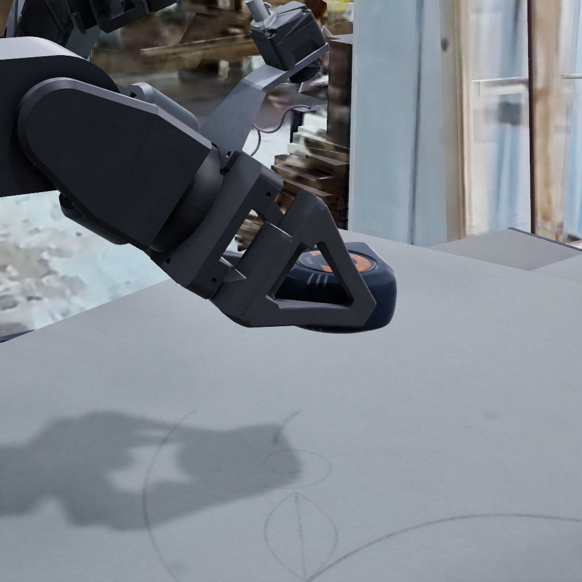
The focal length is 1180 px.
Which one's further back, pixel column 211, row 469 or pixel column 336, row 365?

pixel column 336, row 365

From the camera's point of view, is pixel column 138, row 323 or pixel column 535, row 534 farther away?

pixel column 138, row 323

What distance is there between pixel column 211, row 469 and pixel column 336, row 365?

17.8 cm

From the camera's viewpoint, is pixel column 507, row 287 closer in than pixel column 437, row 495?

no

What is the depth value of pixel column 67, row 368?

82.4 cm

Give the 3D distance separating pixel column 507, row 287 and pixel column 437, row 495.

37.5 cm

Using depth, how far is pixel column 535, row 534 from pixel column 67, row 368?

35.5 cm

